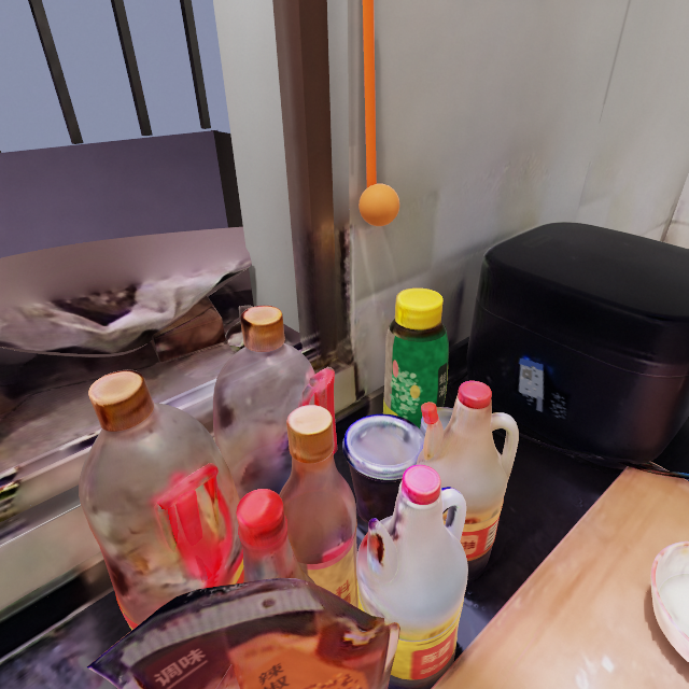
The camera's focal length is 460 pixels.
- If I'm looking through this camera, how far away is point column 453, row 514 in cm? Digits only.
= 35.4
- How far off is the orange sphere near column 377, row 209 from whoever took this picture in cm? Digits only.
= 50.4
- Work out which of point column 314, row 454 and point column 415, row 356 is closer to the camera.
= point column 314, row 454
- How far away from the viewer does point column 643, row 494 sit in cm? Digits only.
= 54.2
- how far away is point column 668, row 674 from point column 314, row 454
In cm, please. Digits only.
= 35.8
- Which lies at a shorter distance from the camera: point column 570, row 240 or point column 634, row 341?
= point column 634, row 341
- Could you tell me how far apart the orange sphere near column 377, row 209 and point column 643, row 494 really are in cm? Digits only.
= 45.2
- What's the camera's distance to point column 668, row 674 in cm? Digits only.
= 38.6
